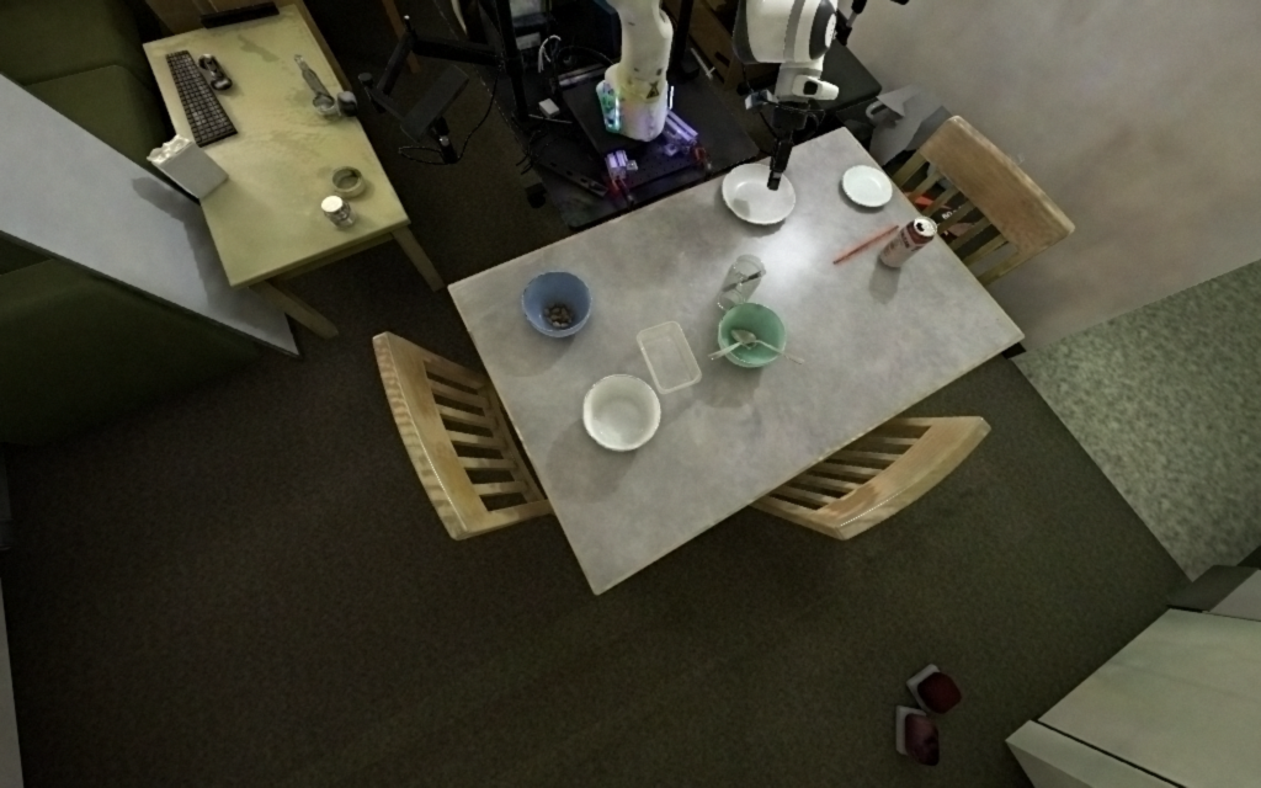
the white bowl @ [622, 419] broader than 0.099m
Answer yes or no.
Yes
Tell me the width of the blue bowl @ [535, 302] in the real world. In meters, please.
0.152m
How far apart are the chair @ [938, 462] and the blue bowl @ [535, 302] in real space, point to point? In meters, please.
0.889m
